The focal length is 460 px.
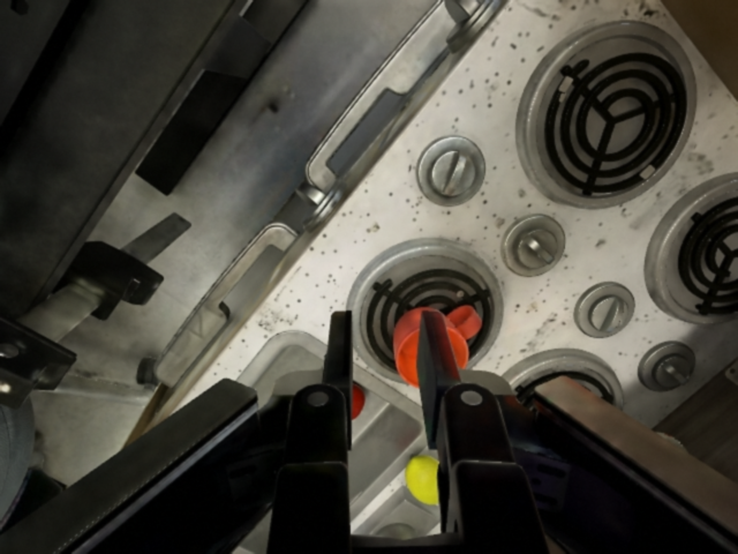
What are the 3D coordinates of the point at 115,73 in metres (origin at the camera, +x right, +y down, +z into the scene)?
(-0.099, -0.080, 0.181)

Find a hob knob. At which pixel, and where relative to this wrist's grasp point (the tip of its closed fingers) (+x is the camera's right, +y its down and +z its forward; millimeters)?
(450, 173), offset (54, -94, 194)

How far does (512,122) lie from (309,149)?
1.963 ft

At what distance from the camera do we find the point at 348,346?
4.80 inches

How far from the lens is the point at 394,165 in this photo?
349 mm

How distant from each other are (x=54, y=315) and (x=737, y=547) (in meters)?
0.26

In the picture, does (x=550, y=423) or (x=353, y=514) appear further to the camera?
(x=353, y=514)

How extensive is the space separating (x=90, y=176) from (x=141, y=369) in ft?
2.90

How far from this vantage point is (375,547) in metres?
0.07

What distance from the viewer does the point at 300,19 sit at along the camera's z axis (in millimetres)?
805

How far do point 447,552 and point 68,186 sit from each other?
20.3 centimetres

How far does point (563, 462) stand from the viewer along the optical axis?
0.305 ft

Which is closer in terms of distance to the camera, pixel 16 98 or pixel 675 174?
pixel 16 98

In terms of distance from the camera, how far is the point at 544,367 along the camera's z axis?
412 millimetres

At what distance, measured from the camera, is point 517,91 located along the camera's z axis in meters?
0.34

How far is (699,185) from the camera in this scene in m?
0.37

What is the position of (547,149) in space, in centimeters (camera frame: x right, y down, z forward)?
(13.1, -9.3, 33.9)

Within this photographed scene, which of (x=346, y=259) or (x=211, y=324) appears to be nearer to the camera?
(x=346, y=259)
